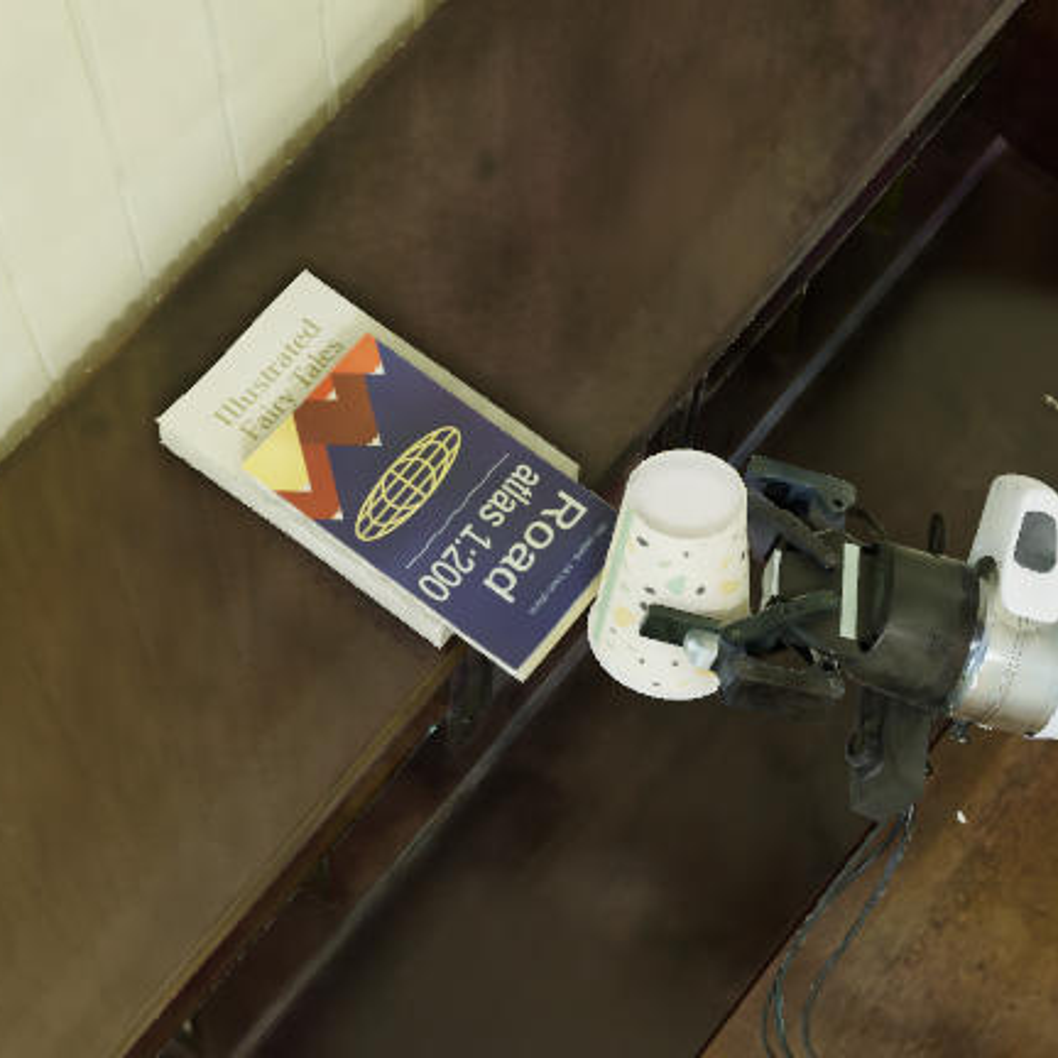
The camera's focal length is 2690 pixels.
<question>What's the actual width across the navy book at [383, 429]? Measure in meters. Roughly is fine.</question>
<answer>0.1</answer>
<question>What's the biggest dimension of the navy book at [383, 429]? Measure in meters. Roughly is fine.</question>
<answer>0.2</answer>
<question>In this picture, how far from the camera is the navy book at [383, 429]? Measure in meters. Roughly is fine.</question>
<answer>1.5</answer>
